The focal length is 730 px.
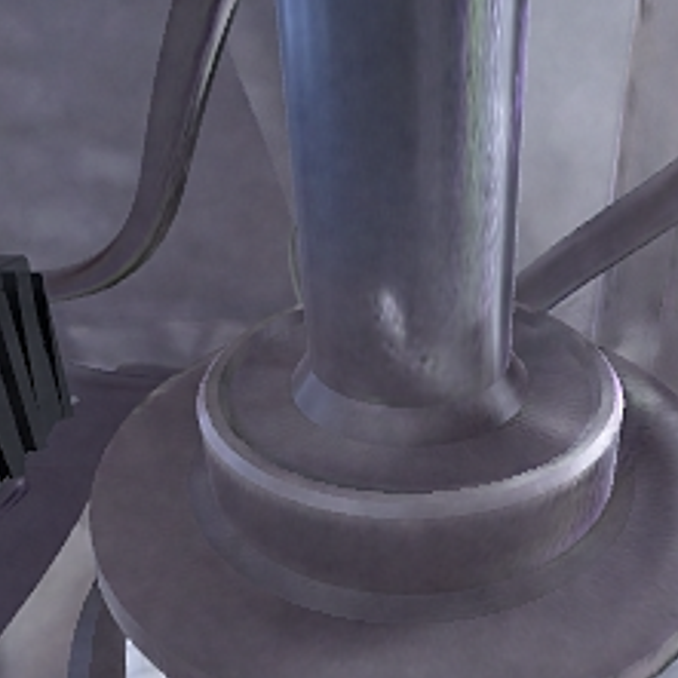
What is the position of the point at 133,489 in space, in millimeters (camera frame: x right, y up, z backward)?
(-49, -37, -184)

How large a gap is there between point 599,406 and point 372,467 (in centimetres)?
5.5

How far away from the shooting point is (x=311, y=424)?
16.7cm

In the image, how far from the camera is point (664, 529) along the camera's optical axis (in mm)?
159

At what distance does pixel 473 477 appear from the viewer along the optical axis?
0.486ft

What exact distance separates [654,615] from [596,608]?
0.037 feet

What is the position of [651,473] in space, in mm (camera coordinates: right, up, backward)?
(79, -34, -176)

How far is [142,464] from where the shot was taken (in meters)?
0.192

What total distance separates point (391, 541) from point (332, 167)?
2.87 inches

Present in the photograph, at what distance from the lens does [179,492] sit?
183 millimetres

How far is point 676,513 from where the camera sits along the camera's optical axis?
0.162 meters

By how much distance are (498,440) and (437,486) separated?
20mm

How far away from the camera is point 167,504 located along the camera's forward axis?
179mm

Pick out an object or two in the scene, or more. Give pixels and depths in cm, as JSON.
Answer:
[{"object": "press ram", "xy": [421, 504], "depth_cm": 13.8}]

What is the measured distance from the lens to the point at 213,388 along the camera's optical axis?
0.591ft
